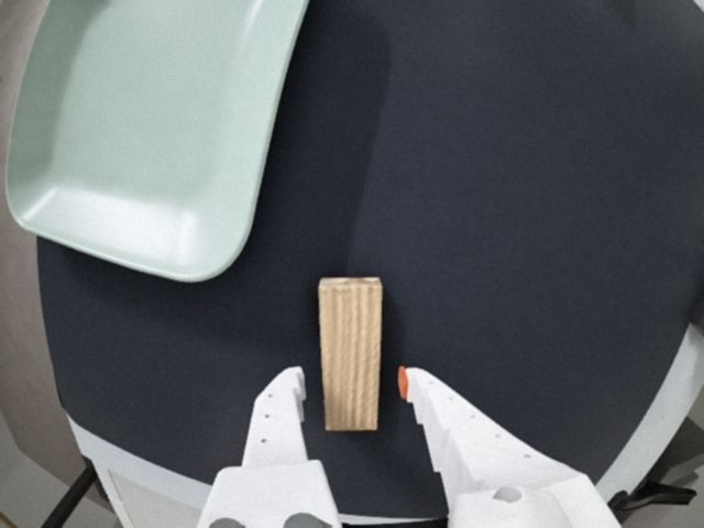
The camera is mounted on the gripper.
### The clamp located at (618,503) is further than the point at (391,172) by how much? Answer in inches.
2.2 in

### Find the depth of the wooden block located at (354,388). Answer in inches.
4.5 in

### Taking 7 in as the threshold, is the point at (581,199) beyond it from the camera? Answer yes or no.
no

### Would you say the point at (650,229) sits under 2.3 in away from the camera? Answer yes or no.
no

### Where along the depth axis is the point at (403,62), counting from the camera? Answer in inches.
3.8 in

